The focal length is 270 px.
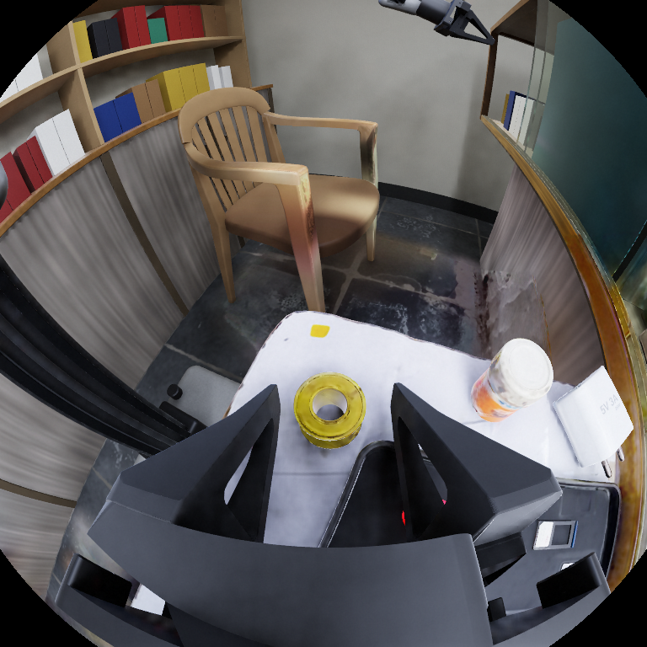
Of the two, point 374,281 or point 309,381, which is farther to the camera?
point 374,281

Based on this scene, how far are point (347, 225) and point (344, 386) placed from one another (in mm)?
707

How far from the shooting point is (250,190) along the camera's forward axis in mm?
946

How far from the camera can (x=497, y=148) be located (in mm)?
1138

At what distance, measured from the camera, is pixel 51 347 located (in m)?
0.219

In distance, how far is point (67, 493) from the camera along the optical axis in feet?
1.835

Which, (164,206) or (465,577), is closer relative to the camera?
(465,577)

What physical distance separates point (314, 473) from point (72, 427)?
1061 mm

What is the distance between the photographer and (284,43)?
102.0 cm

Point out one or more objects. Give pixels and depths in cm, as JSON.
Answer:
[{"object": "yellow roll", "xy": [335, 437], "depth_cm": 10.3}, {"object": "sim tray", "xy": [546, 536], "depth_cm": 7.2}, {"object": "wooden chair", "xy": [309, 201], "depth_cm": 56.2}, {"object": "white phone charger", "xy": [604, 419], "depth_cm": 8.1}]

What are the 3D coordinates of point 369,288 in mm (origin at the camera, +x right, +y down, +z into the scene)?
(202, -154, 1180)

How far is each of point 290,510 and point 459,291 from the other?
125.8cm

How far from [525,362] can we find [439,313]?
3.479 feet

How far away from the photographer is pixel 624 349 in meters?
0.110

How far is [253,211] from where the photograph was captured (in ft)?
2.772

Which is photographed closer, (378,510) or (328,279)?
(378,510)

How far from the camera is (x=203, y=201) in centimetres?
75.4

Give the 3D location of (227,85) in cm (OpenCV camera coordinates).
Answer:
(-49.9, -124.1, 97.0)
